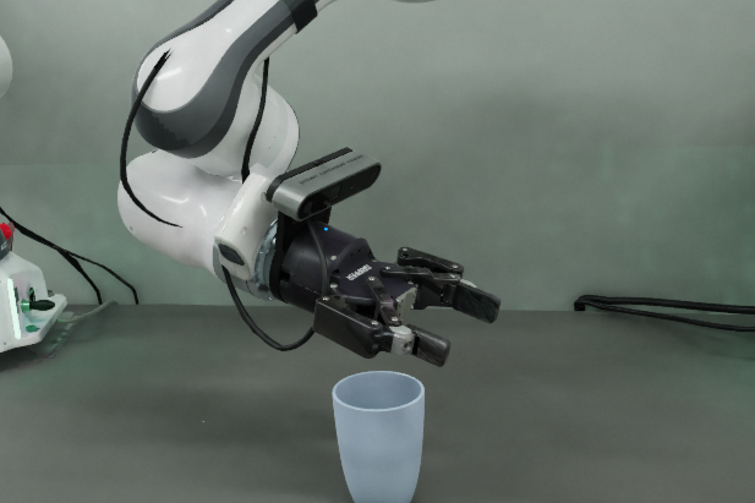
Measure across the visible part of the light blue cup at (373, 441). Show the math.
Real size ~ 7.1 cm
Endpoints: (337, 441), (422, 441)
Size in pixels = 422 - 337 = 85 px
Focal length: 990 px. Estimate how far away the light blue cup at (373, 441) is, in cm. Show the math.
Depth = focal length * real size / size in pixels = 990 * 7.1 / 85 = 82.7 cm
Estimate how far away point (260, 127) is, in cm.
83.6
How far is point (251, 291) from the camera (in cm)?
84.5
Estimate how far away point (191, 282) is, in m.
1.39
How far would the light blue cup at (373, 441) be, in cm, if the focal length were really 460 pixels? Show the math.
Depth = focal length * real size / size in pixels = 460 * 7.1 / 85 = 38.4 cm
